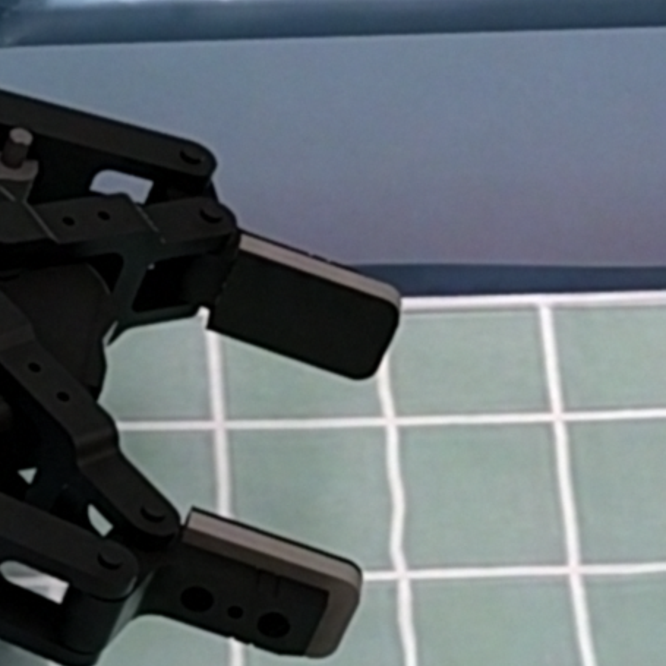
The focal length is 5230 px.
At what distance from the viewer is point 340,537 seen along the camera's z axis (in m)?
1.162

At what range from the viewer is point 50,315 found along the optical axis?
1.058m

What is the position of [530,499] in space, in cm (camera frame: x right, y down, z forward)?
(4.4, 3.7, 117.2)

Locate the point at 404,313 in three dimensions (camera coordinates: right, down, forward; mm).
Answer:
(17, -4, 1214)

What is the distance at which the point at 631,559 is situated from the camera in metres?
1.160

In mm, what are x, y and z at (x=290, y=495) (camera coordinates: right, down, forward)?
(-9, 36, 1171)

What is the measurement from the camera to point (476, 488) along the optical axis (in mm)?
1174

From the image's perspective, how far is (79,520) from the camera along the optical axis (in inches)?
40.99

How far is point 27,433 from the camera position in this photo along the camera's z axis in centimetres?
104.0

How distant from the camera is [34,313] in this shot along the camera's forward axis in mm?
1057

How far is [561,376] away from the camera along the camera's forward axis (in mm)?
1199

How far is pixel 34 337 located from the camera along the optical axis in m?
1.041
